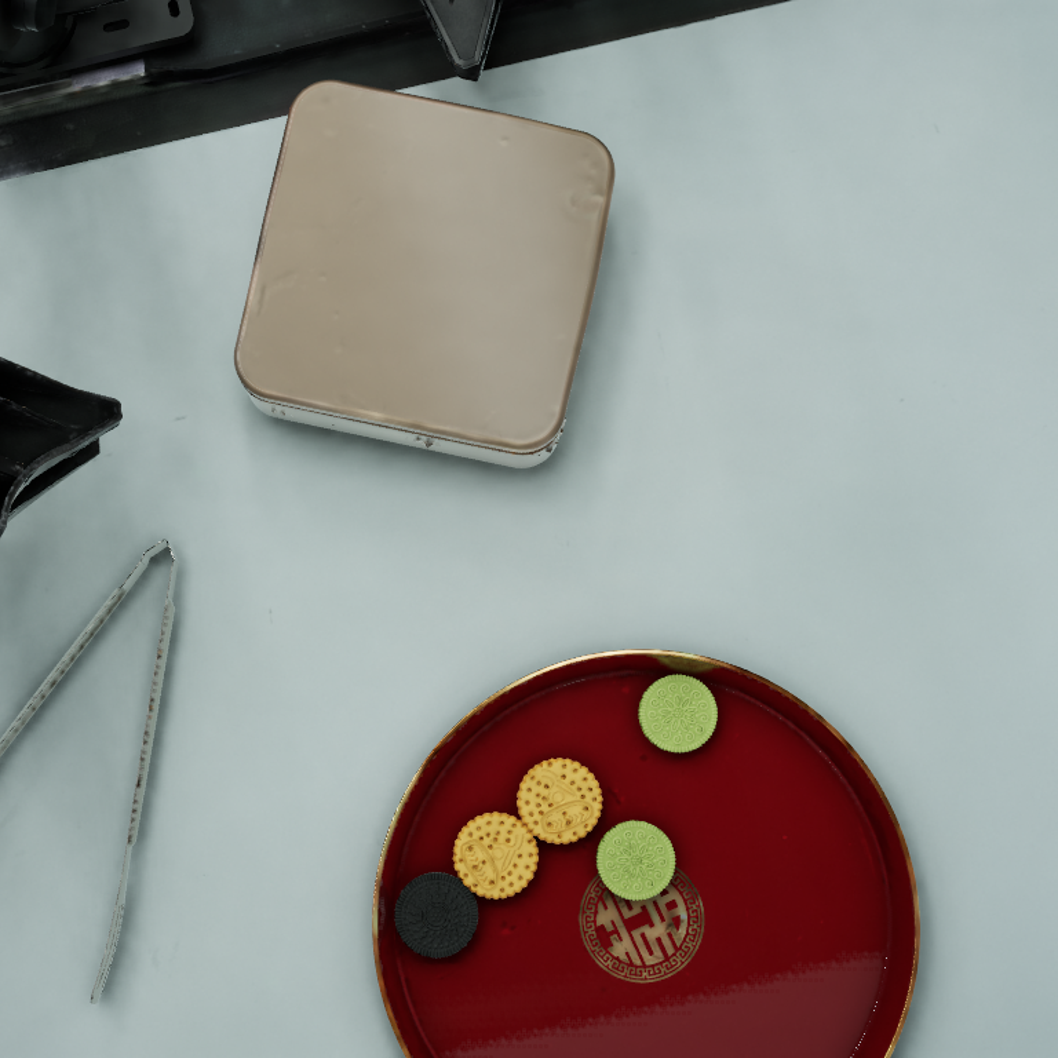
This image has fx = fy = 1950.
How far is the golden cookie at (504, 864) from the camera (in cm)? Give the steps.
Actual size ≈ 4.8 cm
Edge pixels: (465, 825), (526, 886)
Size in pixels = √((526 − 465)² + (886 − 825)²) = 86 px
Distance from the camera = focal length × actual size / size in pixels = 1950 × 4.8 / 86 = 108.8 cm
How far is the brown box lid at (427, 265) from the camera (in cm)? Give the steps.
Actual size ≈ 18.9 cm
Edge pixels: (260, 231), (592, 300)
Size in pixels = √((592 − 260)² + (300 − 231)²) = 339 px
Distance from the camera = focal length × actual size / size in pixels = 1950 × 18.9 / 339 = 108.7 cm
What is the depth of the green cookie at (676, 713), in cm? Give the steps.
Actual size ≈ 4.4 cm
Edge pixels: (640, 726), (714, 701)
Size in pixels = √((714 − 640)² + (726 − 701)²) = 78 px
Distance from the camera = focal length × actual size / size in pixels = 1950 × 4.4 / 78 = 110.0 cm
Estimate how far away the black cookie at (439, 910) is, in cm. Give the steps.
Actual size ≈ 4.6 cm
Edge pixels: (406, 944), (465, 885)
Size in pixels = √((465 − 406)² + (944 − 885)²) = 83 px
Distance from the camera = focal length × actual size / size in pixels = 1950 × 4.6 / 83 = 108.1 cm
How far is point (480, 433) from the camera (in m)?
1.071
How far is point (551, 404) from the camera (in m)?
1.072
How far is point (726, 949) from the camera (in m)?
1.099
